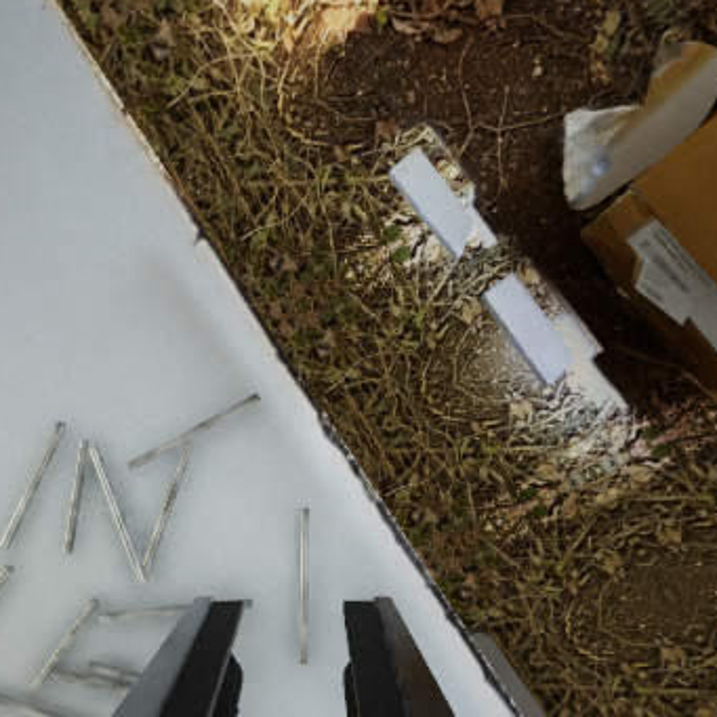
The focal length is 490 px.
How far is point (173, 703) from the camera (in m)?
0.081
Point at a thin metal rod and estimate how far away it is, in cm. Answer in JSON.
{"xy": [305, 627], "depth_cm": 14.8}
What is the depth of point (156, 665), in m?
0.091
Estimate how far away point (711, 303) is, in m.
0.657
